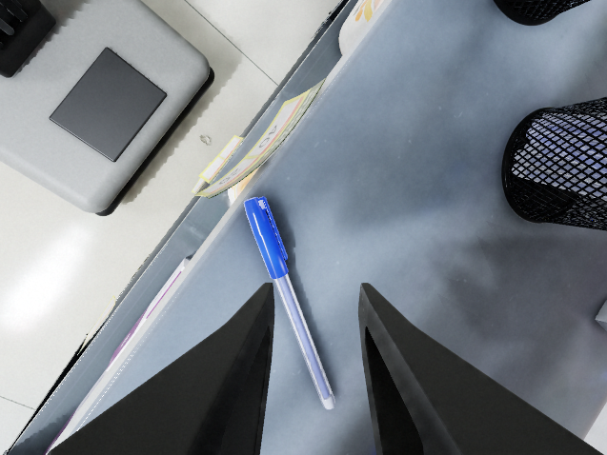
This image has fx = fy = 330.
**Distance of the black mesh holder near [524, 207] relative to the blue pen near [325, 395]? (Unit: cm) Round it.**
I'd say 18 centimetres.

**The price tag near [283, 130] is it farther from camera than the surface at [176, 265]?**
No

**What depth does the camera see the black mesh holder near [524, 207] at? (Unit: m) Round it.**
Looks like 0.23 metres.

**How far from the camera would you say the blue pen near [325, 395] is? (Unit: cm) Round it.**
Depth: 20 centimetres.

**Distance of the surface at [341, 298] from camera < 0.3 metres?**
Yes

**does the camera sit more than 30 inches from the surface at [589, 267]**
No

